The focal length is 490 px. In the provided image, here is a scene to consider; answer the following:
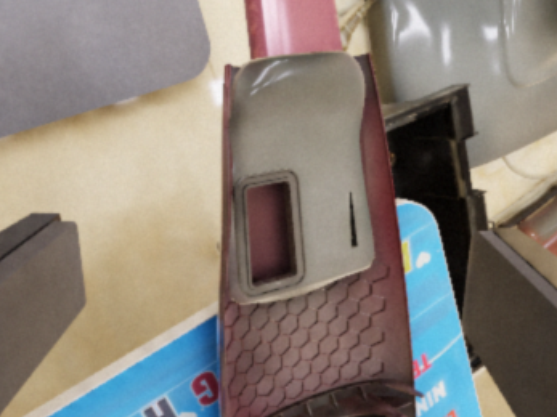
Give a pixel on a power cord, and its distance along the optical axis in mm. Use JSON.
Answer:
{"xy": [358, 13], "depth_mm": 508}

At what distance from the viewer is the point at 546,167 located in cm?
74.0

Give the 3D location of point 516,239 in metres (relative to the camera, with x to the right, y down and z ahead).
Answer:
(0.033, 0.004, 0.069)

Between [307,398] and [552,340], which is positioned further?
[307,398]

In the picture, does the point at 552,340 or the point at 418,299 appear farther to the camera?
the point at 418,299

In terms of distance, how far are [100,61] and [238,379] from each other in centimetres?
29.1

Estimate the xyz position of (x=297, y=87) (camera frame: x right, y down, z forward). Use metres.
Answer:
(0.008, -0.047, 0.193)

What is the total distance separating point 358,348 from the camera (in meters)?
0.267

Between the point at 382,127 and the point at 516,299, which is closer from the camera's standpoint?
the point at 516,299

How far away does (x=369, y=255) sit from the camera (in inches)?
9.55

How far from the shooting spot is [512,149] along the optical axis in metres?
0.647

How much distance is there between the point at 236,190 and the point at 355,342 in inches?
4.63

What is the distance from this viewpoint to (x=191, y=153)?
1.592 feet

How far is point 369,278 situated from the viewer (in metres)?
0.253

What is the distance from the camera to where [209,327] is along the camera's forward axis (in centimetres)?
23.2

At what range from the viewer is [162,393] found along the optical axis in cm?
22.7

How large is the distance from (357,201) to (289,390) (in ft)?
0.352

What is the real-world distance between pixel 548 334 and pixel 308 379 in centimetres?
22.6
